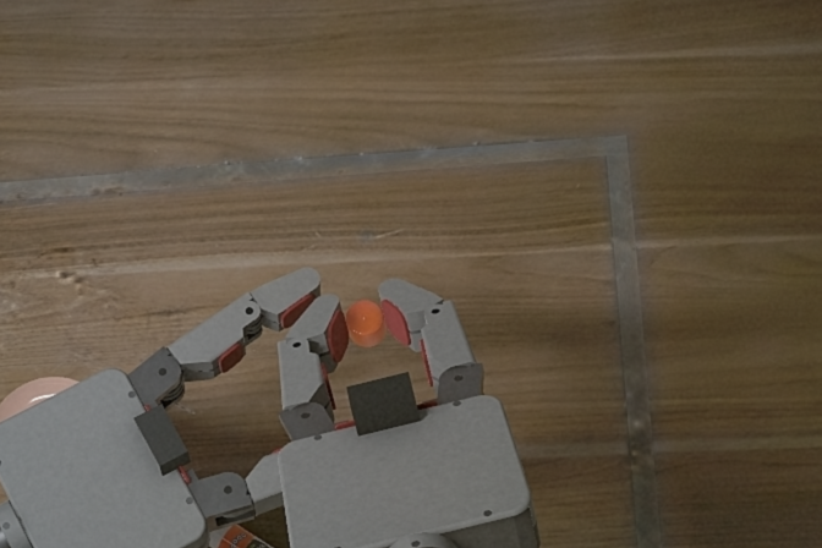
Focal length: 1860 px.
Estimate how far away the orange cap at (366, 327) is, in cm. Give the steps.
Actual size ≈ 3.4 cm
Opposite edges: (359, 301), (372, 345)
Size in pixels = √((372 - 359)² + (345 - 301)²) = 46 px
Depth = focal length · actual size / size in pixels = 1860 · 3.4 / 46 = 137.5 cm
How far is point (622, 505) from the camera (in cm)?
146.5
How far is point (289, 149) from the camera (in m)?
1.593
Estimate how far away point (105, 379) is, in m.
1.326
